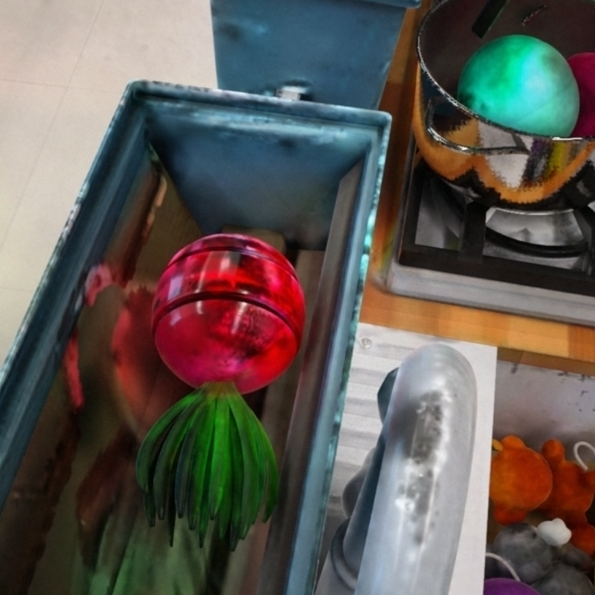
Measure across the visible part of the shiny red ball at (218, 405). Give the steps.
True size ≈ 9.3 cm
Edge pixels: (206, 532), (236, 234)
Size in pixels = √((236 − 206)² + (532 − 234)²) = 300 px
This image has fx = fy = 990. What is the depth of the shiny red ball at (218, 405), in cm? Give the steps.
Depth = focal length × true size / size in pixels = 990 × 9.3 / 300 = 30.7 cm
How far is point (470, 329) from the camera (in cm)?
51.3
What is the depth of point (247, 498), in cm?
27.0
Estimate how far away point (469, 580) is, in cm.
42.7
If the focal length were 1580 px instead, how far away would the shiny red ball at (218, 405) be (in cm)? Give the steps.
Depth = focal length × true size / size in pixels = 1580 × 9.3 / 300 = 49.0 cm
